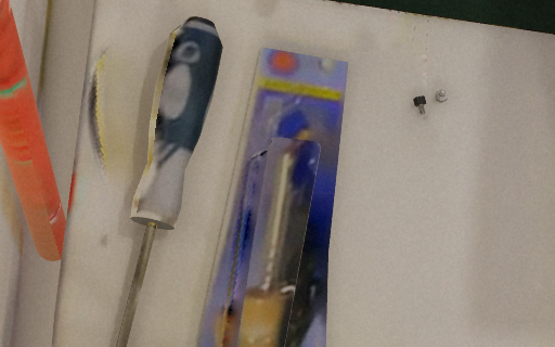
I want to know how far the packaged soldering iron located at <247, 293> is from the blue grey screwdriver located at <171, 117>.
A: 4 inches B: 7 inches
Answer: A
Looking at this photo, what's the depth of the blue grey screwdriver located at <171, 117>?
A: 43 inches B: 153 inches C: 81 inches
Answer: A
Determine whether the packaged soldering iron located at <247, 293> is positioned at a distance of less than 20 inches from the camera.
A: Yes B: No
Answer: B
